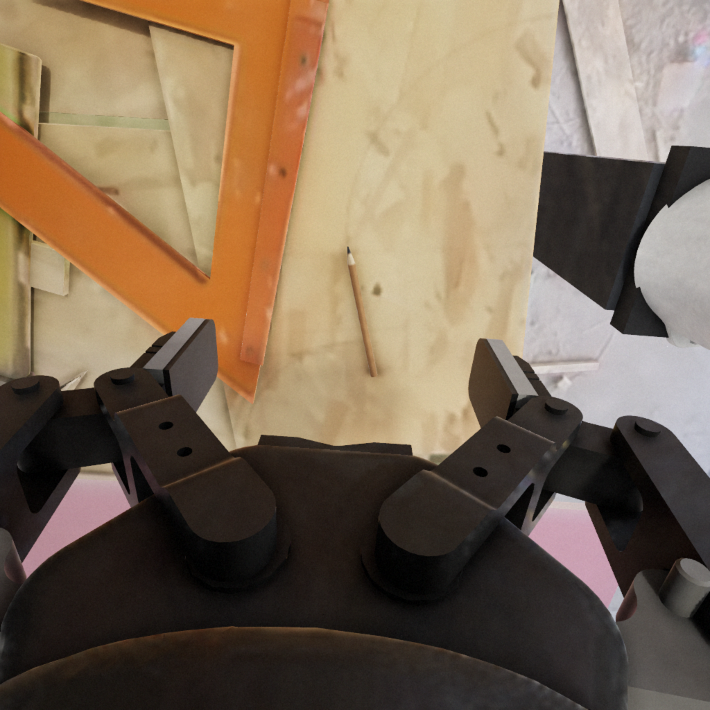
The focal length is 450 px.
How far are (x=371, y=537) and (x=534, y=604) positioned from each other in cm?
2.4

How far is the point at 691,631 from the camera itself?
67 mm

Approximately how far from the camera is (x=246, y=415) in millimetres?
498

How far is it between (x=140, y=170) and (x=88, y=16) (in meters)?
0.118

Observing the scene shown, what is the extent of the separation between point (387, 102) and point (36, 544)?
0.683 metres

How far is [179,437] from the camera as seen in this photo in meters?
0.079

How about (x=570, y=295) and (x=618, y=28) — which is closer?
(x=618, y=28)

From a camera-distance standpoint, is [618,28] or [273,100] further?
[618,28]

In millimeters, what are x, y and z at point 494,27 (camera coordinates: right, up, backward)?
(106, 250, -345)

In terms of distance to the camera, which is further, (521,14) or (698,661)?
(521,14)

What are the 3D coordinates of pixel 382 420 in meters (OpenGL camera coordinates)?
(0.030, -0.072, -0.494)

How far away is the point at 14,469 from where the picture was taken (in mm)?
85

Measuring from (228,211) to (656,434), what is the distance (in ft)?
1.211

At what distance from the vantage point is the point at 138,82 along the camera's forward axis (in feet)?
1.268

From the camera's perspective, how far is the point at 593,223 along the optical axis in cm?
50.4

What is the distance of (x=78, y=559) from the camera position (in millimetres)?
63

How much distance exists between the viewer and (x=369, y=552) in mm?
66
